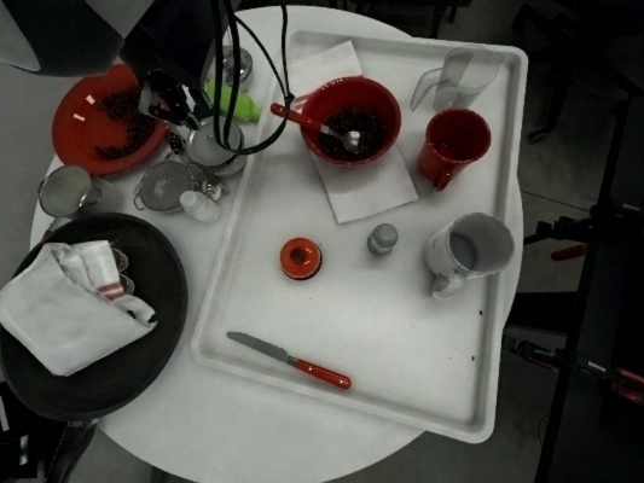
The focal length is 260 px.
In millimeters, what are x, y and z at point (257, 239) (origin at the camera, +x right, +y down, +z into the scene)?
(-113, -3, 456)

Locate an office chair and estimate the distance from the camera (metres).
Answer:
(566, 51), 1.120 metres

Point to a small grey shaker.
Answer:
(388, 238)

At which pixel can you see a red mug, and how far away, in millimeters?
(463,145), 440 millimeters

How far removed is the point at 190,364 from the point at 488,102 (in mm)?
693

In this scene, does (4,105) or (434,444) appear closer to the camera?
(4,105)

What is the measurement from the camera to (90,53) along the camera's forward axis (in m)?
0.125

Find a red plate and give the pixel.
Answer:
[80, 114]

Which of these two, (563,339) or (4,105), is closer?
(4,105)

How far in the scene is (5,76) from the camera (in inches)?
21.83

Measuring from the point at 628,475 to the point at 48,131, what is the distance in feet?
3.952

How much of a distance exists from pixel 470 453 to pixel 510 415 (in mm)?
206

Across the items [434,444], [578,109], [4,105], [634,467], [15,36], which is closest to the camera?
[15,36]

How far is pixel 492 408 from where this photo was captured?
0.351 meters

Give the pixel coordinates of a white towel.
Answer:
[71, 332]

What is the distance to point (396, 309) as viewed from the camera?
0.412 meters

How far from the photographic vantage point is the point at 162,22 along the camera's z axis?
224 mm

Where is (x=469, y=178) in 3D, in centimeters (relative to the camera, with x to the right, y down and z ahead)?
(25.2, -10.8, 44.9)

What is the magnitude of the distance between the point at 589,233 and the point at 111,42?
58.0 cm

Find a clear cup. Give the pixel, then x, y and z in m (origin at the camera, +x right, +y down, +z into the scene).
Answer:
(462, 77), at (0.247, -0.288, 0.461)

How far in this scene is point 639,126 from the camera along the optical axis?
1.274ft

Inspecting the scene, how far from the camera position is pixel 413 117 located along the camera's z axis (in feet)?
1.583

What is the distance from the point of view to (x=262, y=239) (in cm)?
45.5
